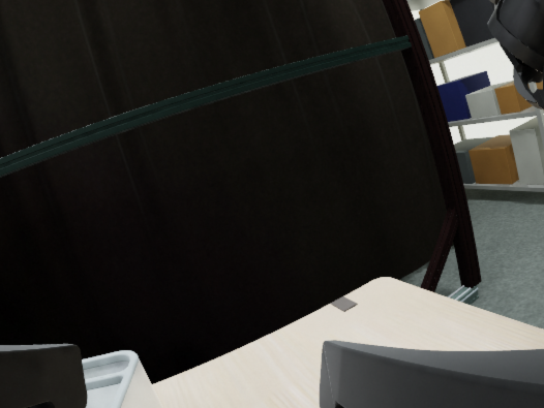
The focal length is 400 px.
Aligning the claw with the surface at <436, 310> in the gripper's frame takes 21 cm to the right and 11 cm down.
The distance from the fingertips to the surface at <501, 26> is 24 cm.
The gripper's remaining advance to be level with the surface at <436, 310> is 30 cm.
